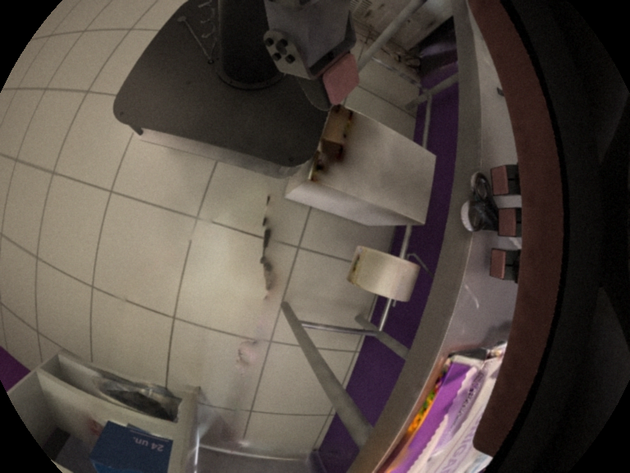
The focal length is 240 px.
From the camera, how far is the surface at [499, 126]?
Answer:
I'd estimate 19.6 centimeters.
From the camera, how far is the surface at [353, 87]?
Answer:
I'd estimate 10.3 centimeters.
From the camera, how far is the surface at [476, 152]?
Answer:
I'd estimate 19.0 centimeters.
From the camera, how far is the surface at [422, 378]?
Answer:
I'd estimate 17.8 centimeters.
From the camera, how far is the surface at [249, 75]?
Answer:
I'd estimate 46.9 centimeters.
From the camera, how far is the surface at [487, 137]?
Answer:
I'd estimate 18.6 centimeters.
